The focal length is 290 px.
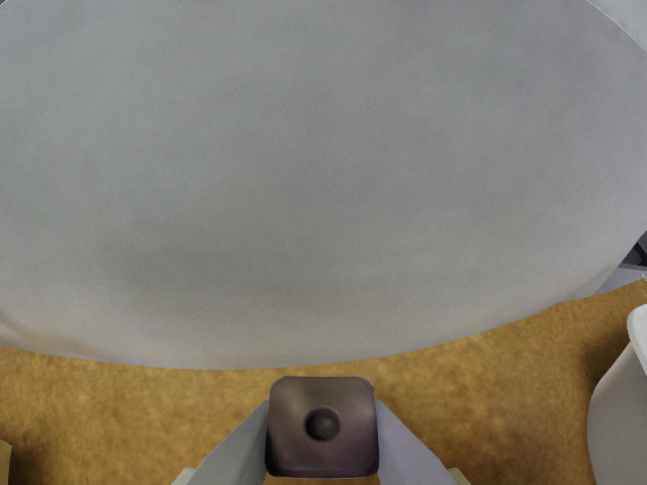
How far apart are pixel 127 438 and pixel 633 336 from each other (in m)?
0.370

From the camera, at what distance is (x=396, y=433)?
0.226 feet

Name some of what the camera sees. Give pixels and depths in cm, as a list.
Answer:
- dark block (318,422): 8.6 cm

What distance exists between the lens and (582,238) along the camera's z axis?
0.139 meters

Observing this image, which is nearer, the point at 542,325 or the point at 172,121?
the point at 172,121

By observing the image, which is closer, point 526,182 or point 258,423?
point 258,423

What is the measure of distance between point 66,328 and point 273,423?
184mm

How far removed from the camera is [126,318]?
0.137 m

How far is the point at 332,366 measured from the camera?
21.1 centimetres

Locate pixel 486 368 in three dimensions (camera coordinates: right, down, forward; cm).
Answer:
(13.6, 10.5, 20.1)

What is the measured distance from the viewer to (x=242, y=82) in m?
0.061

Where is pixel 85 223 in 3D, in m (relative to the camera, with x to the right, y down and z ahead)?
(-0.089, -0.007, 0.084)

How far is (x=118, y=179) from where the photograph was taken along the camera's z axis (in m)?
0.073

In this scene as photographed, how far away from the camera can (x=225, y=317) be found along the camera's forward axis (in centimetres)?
14.2

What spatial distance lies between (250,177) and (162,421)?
205mm

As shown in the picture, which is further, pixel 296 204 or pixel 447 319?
pixel 447 319

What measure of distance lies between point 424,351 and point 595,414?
0.178 metres

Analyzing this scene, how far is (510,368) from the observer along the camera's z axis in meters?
0.198
